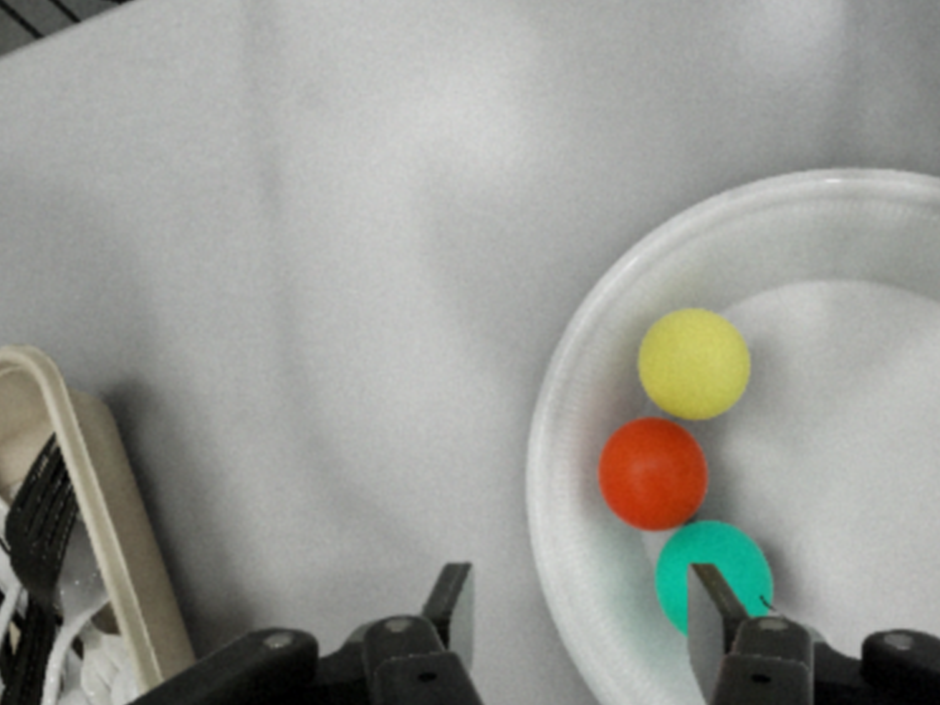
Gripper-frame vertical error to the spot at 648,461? Up 2.0 cm
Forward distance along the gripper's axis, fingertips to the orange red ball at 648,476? About 7.4 cm
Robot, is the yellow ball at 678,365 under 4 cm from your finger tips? Nope
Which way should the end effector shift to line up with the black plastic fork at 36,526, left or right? Left
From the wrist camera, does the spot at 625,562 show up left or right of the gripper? Right
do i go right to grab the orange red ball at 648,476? Yep
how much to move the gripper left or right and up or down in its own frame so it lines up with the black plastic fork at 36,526 Left 22.7 cm; down 1.9 cm
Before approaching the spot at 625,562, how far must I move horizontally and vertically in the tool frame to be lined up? Right 2.0 cm; down 2.3 cm
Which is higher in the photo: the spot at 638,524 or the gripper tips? The spot at 638,524
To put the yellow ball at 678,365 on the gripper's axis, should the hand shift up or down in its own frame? Up
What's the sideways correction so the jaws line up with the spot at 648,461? Right 2.5 cm
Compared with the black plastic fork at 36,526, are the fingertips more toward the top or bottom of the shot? Bottom
